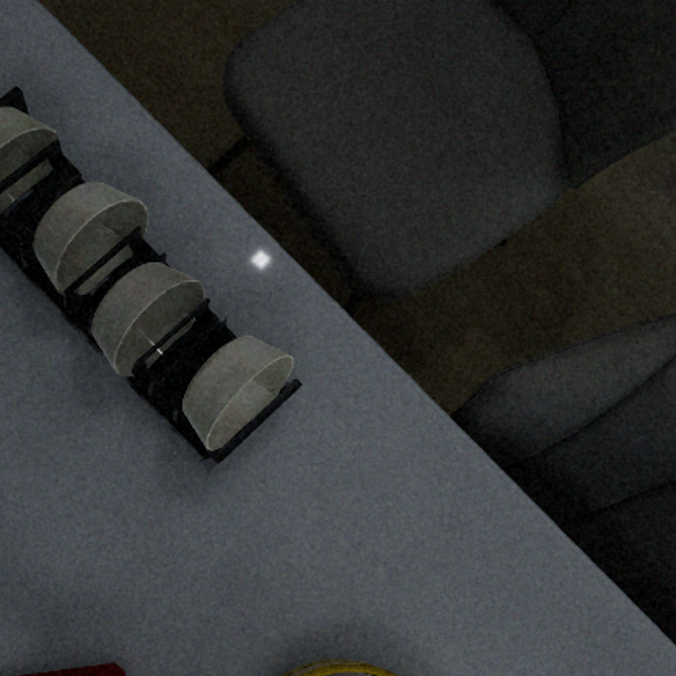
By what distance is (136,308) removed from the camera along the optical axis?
94.5 cm

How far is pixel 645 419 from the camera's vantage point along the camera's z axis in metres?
1.156

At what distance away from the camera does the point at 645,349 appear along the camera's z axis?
3.557 feet

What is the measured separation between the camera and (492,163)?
1.494 meters

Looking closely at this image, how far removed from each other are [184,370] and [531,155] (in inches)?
27.53

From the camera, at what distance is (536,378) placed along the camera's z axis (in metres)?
1.126

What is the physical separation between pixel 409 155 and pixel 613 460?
1.666ft

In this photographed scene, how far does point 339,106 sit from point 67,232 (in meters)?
0.608

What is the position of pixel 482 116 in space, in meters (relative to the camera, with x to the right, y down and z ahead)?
(0.202, -0.308, 1.505)

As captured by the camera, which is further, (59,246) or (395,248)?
(395,248)

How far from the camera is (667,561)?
1.246 m

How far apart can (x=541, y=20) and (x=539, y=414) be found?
64.1 centimetres

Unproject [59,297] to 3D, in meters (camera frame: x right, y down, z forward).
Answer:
(-0.269, -0.039, 1.034)

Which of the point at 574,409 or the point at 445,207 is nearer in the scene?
the point at 574,409

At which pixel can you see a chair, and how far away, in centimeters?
[437, 35], 151.9 centimeters

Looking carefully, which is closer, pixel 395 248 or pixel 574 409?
pixel 574 409

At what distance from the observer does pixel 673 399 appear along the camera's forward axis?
1122 mm

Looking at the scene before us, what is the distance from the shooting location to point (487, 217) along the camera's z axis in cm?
148.1
